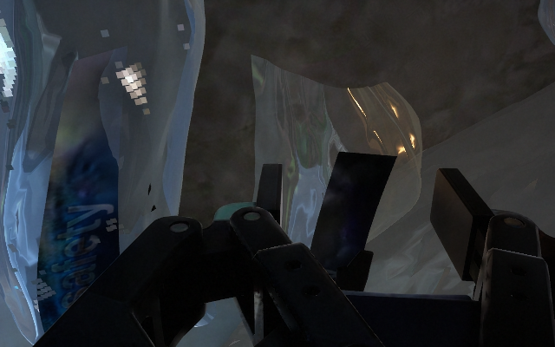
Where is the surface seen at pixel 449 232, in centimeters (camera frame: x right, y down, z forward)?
(5.5, 1.9, 15.4)

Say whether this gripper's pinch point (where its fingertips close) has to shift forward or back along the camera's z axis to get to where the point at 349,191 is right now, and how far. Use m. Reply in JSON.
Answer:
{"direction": "back", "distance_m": 0.028}

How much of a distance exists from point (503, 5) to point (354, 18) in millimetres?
53

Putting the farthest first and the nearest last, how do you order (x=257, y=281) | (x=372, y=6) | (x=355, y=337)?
(x=372, y=6) > (x=257, y=281) > (x=355, y=337)

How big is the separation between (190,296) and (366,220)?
60mm

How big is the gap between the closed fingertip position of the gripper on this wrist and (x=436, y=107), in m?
0.048

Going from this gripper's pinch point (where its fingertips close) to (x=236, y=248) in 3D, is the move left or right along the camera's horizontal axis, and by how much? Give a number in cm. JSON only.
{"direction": "left", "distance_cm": 3.9}

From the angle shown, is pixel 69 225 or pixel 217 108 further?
pixel 217 108

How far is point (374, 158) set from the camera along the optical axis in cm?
14.3

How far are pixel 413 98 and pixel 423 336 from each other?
116 millimetres

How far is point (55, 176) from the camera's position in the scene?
0.113 m

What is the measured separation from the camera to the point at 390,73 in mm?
179

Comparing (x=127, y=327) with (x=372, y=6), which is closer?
(x=127, y=327)

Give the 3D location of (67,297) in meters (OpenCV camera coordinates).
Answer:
(-0.060, 0.036, 0.139)

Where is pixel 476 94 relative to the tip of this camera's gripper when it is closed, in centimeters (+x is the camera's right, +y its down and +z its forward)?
(4.9, -3.6, 1.3)

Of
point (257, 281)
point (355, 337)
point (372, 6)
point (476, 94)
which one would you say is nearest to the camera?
point (355, 337)

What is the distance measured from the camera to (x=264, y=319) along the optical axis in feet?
0.350

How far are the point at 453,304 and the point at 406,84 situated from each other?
0.104 meters

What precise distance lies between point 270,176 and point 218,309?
106mm

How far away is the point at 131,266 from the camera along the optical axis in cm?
10.6

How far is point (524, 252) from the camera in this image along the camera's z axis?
113 mm

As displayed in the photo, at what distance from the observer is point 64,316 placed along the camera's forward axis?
91 mm

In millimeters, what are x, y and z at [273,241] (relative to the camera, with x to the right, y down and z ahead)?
(-1, 16, 115)

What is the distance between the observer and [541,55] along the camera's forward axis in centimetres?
18.3

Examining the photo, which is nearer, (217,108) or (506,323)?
(506,323)

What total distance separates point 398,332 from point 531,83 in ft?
0.461

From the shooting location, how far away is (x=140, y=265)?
10.7cm
